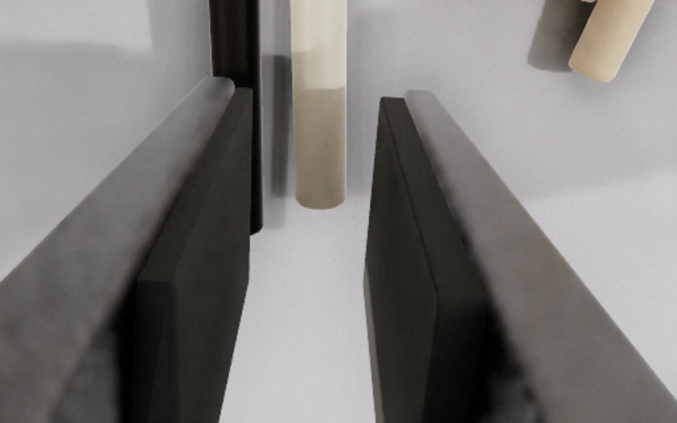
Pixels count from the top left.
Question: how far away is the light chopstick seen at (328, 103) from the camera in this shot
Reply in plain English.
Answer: Seen from the camera, the light chopstick seen at (328, 103) lies at a depth of 0.088 m.

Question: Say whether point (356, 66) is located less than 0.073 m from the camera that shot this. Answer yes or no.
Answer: no

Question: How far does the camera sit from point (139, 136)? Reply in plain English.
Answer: Measured from the camera, point (139, 136) is 0.113 m away.

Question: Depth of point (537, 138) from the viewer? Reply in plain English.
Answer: The distance between the lens and point (537, 138) is 0.114 m.

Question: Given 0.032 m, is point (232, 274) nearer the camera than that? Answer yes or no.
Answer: no

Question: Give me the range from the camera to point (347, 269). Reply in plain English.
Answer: Point (347, 269) is at a depth of 0.123 m.

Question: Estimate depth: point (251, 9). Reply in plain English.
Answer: In camera coordinates, point (251, 9) has a depth of 0.093 m.

